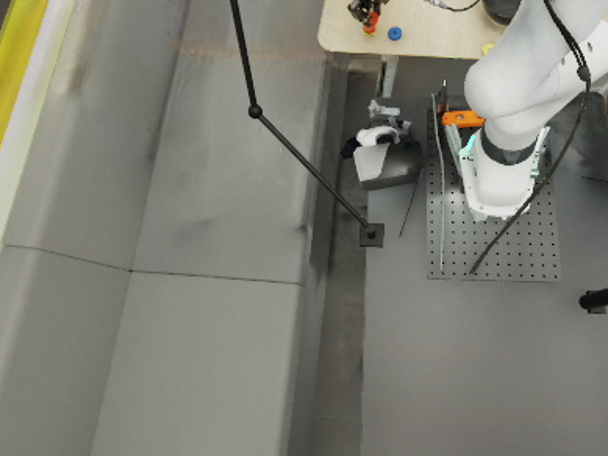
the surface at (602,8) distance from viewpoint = 53.1 cm.
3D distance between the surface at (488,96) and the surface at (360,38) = 58.5 cm.
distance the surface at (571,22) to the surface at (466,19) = 62.7 cm.
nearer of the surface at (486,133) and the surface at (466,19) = The surface at (486,133).
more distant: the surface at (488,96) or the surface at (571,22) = The surface at (488,96).
